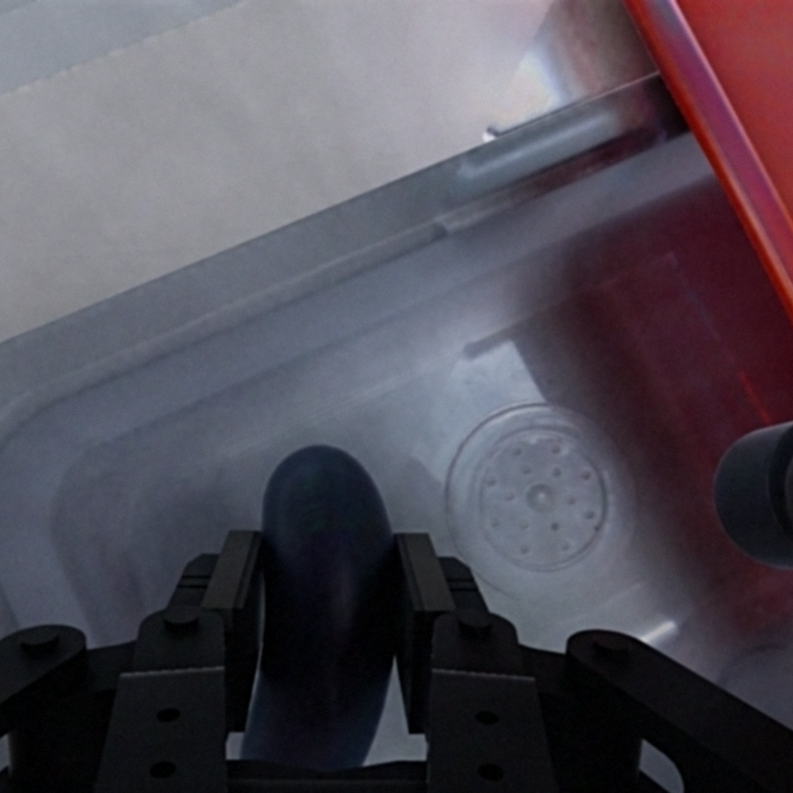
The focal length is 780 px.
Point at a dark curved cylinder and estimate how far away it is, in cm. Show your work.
Pixel: (345, 570)
Opposite edges: (265, 602), (396, 614)
Size in the image = √((396 - 265)² + (614 - 602)²) = 132 px
Physical size ≈ 2.4 cm
Distance from the camera = focal length · physical size / size in the image = 780 · 2.4 / 132 = 14.2 cm
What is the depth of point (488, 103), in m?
0.194
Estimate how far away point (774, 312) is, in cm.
26.2
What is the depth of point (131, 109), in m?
0.182
